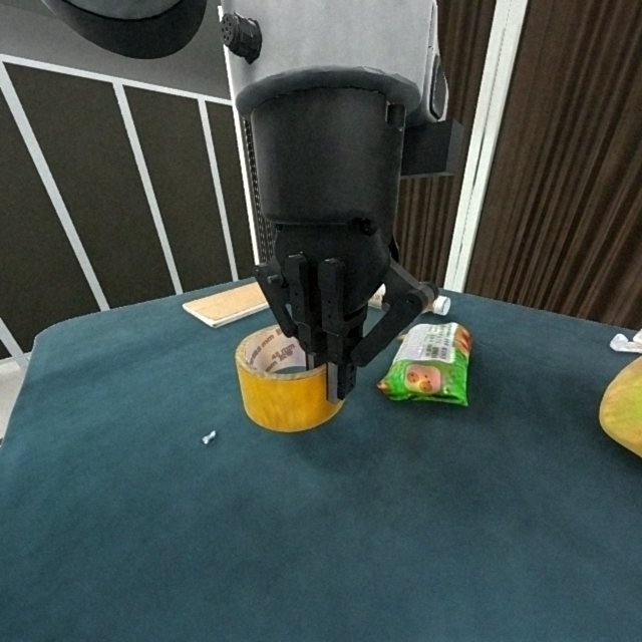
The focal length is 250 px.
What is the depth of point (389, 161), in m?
0.111
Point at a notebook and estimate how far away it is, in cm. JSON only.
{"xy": [221, 312], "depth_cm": 49.6}
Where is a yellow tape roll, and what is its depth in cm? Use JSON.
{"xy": [284, 392], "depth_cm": 17.3}
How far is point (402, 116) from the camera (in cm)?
11.3
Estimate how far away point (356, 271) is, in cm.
13.3
